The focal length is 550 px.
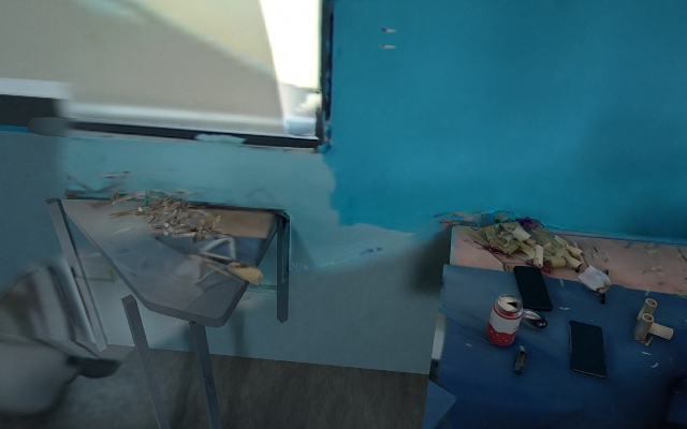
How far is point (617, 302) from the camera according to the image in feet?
4.58

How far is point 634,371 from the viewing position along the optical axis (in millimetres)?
1224

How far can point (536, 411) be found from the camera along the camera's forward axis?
1.15 m

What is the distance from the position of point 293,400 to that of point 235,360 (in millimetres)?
294

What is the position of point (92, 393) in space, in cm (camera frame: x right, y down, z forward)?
(-91.3, 65.1, 199.9)

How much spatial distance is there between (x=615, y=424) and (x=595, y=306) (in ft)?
1.09

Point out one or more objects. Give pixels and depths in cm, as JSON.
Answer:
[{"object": "black smartphone", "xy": [539, 299], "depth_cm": 137.6}, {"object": "crushed white packet", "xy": [590, 277], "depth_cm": 145.0}, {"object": "upright bamboo tube", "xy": [642, 322], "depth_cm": 127.3}, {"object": "glossy oval gadget", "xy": [532, 320], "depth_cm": 130.3}]

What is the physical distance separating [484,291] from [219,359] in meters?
1.18

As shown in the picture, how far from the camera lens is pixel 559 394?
3.835 feet

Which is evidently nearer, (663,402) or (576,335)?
(663,402)

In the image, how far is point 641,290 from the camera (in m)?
1.44

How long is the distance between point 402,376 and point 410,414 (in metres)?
0.16

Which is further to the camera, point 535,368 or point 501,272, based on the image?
point 501,272

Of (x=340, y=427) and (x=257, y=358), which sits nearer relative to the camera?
(x=340, y=427)

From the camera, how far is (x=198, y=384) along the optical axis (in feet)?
6.71

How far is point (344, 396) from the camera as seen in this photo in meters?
2.03

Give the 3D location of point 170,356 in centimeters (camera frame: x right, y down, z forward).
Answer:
(-67.7, 55.6, 214.2)

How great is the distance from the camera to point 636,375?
1214 mm
